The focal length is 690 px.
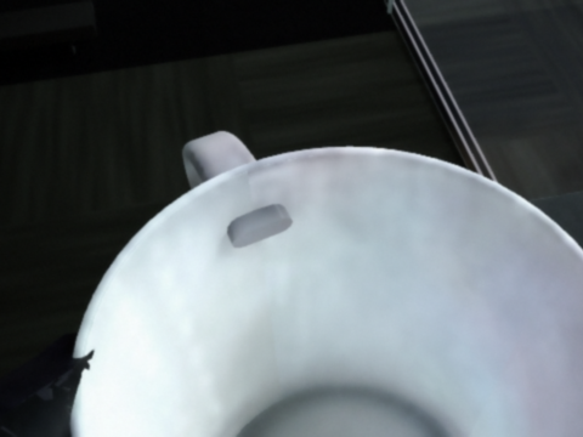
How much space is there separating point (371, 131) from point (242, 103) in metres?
0.211

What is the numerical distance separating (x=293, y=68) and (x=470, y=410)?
1.047 m

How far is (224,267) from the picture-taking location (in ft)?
0.402

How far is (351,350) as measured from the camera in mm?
157

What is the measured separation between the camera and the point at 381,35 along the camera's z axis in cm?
120.2

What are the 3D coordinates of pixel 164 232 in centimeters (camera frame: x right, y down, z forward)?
(-1.9, 0.2, 10.6)

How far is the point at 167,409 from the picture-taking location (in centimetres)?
12.5

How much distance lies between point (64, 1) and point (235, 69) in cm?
38.0

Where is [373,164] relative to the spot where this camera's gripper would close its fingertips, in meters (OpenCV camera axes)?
(0.005, -0.035, 0.001)

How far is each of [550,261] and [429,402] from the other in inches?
2.63

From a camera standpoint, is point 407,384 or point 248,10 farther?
point 248,10

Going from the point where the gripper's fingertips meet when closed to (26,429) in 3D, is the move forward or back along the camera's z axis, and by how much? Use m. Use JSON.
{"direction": "back", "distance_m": 0.040}

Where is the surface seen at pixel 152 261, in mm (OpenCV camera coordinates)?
(-21, 7, 106)

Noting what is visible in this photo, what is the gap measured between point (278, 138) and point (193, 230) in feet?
3.105

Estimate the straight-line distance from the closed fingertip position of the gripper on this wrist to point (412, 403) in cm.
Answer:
5.8

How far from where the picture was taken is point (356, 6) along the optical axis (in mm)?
1256

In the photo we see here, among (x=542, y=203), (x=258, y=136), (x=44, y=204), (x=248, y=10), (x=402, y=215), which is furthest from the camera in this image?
(x=248, y=10)

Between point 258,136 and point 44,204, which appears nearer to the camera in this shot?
point 44,204

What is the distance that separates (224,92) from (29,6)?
44.3 centimetres

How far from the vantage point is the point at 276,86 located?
3.687 feet

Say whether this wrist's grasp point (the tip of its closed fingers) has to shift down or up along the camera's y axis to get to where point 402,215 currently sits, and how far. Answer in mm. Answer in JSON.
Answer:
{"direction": "up", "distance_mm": 27}

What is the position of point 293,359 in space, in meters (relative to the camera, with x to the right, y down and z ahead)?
(0.000, 0.032, 0.157)

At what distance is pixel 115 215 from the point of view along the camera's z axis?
963mm

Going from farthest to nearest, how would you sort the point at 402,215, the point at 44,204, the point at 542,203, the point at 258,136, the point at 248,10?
the point at 248,10
the point at 258,136
the point at 44,204
the point at 542,203
the point at 402,215

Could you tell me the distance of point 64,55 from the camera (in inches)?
46.25

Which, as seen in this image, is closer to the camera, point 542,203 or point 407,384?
point 407,384

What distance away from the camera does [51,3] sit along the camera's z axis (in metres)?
1.281
